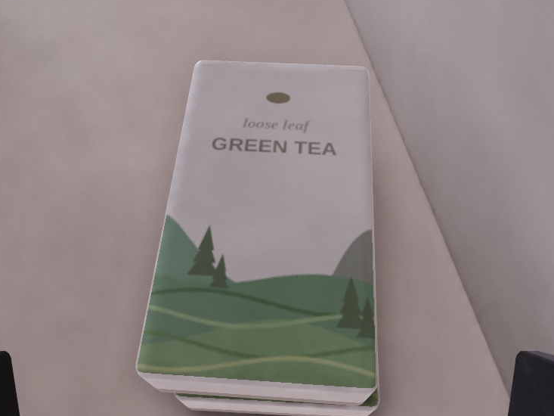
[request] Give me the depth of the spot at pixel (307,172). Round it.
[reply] Roughly 0.14m.
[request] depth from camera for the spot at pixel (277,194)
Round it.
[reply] Roughly 0.14m.
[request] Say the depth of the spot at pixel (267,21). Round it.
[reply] Roughly 0.24m.
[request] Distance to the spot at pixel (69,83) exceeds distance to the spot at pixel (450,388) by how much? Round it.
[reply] Roughly 0.06m.
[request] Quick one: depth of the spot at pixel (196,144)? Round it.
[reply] Roughly 0.15m.
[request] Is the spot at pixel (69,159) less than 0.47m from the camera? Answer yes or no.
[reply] Yes.
